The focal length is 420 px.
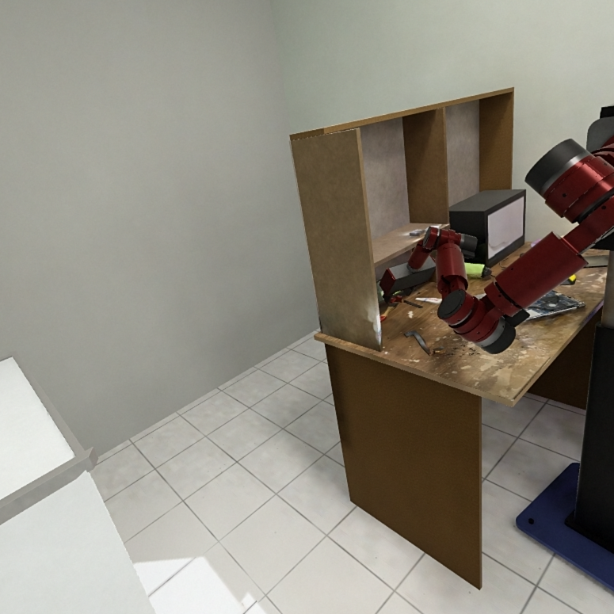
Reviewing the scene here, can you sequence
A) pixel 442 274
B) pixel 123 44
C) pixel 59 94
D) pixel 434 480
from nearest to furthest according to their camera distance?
1. pixel 442 274
2. pixel 434 480
3. pixel 59 94
4. pixel 123 44

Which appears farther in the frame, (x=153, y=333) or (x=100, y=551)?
(x=153, y=333)

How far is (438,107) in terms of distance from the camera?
1.416 m

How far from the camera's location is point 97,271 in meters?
2.035

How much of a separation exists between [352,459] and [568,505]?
76.1cm

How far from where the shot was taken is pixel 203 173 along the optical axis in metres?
2.346

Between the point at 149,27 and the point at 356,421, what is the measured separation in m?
2.087

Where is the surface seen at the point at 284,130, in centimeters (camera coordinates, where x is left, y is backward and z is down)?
(15.1, -269.0, -113.7)

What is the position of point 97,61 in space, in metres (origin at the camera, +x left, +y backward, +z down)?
(0.980, -1.873, -1.142)

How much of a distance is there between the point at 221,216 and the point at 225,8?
3.665ft

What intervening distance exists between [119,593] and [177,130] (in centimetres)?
212.1

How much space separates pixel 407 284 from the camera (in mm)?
1251

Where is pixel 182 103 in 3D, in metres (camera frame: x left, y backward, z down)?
(0.671, -2.191, -1.089)

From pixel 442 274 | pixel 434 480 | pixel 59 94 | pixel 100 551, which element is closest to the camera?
pixel 100 551

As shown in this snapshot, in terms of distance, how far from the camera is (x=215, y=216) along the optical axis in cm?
245.1

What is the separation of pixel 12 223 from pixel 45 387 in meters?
0.792

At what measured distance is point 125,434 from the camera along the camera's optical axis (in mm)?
2292

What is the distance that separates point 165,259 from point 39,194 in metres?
0.683

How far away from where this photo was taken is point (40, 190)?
5.906ft

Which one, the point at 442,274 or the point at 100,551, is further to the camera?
the point at 442,274

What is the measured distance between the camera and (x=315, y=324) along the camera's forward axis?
10.559 ft

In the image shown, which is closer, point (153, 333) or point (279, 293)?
point (153, 333)

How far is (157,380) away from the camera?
2371 millimetres
